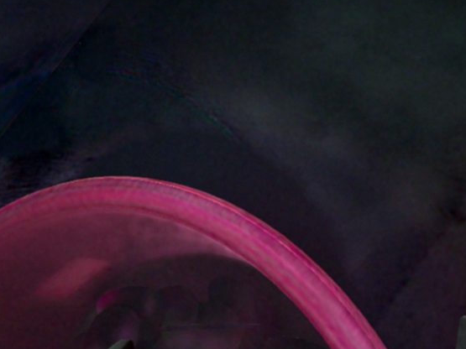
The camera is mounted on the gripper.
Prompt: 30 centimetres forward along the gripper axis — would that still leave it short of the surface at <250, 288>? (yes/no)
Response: no

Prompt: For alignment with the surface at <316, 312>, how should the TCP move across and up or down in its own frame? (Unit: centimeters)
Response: right by 0.9 centimetres; down by 3.9 centimetres

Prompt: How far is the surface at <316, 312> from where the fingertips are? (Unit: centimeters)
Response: 6.9 centimetres

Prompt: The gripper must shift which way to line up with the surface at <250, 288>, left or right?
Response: left

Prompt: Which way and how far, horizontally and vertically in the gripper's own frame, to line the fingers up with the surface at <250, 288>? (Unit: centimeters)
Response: left by 2.8 centimetres; down by 10.2 centimetres

